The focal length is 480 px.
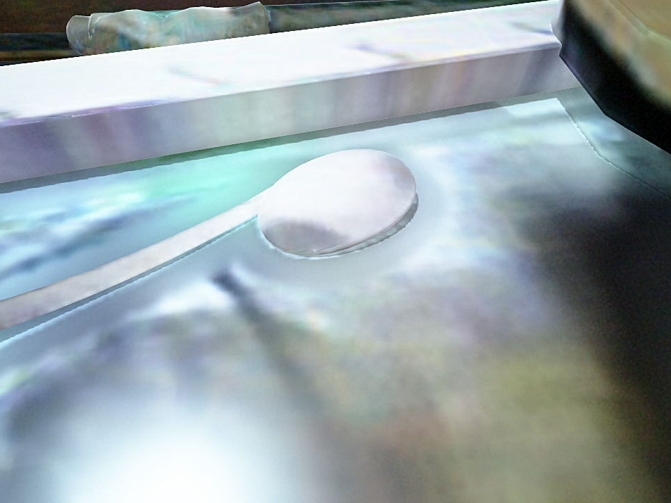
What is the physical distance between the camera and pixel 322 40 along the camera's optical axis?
0.163 m

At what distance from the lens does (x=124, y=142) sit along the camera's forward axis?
0.148 metres

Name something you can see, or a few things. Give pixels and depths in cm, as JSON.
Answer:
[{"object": "spoon", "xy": [326, 192], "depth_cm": 14.1}]

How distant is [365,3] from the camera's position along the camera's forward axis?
18.4 cm

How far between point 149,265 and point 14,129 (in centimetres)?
5.4

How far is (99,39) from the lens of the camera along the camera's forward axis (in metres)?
0.166

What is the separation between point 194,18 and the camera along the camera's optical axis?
0.169m

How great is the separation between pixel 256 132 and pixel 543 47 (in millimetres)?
104

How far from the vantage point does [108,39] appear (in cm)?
16.5

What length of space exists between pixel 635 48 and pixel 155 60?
14.3 centimetres

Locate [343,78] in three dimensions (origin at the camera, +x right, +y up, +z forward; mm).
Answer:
(3, 55, 152)

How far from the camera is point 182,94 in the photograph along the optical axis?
0.470 feet

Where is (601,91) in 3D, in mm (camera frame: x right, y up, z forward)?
(85, 51, 151)

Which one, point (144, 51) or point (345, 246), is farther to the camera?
point (144, 51)

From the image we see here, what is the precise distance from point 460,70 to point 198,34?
0.092 m

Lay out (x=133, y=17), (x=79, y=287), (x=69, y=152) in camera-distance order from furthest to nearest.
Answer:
(x=133, y=17) → (x=69, y=152) → (x=79, y=287)

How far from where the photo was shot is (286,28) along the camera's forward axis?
17.6cm

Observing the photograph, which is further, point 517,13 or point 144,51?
point 517,13
